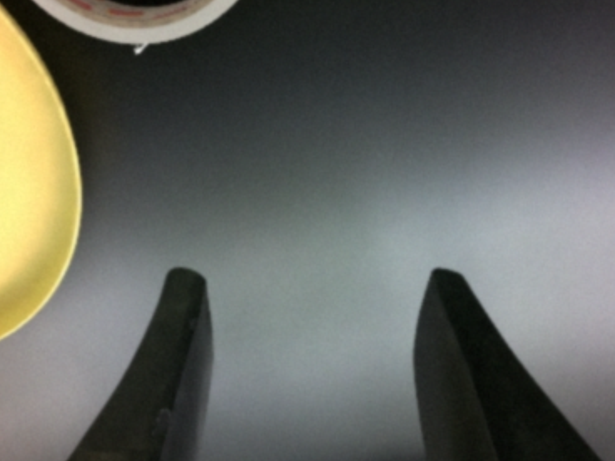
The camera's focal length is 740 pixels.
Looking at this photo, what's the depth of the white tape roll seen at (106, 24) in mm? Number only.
237

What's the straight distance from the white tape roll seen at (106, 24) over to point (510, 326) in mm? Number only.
202

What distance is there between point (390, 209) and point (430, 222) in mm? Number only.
17

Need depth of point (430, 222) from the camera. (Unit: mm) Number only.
292

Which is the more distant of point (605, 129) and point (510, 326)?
point (510, 326)

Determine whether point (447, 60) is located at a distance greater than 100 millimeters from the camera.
Yes

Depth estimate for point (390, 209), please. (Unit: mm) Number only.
289

